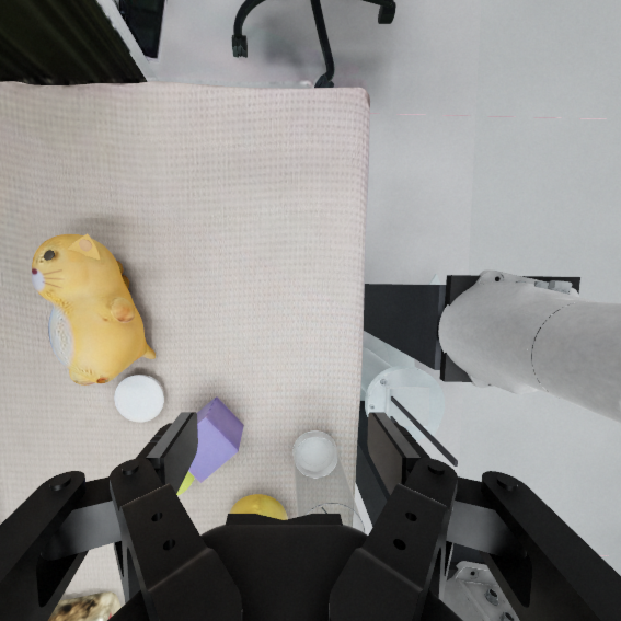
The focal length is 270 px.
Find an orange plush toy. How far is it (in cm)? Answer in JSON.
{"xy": [92, 335], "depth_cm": 32.5}
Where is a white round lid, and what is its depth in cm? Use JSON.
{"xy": [148, 397], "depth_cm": 42.0}
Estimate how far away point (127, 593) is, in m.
0.068
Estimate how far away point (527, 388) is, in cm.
33.6
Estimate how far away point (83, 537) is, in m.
0.080
